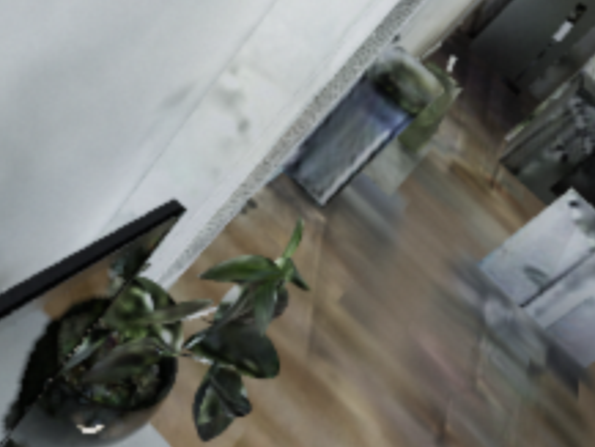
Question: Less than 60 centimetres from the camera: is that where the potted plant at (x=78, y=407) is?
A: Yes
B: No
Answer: B

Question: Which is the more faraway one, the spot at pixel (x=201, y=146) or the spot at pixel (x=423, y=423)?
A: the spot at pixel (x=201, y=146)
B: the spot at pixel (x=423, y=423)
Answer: B

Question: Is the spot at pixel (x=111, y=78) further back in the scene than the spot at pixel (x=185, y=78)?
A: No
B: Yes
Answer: A

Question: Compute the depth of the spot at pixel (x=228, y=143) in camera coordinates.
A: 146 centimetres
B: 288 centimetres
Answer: A

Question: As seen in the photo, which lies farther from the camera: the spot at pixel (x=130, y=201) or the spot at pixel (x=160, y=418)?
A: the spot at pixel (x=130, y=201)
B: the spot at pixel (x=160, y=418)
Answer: B

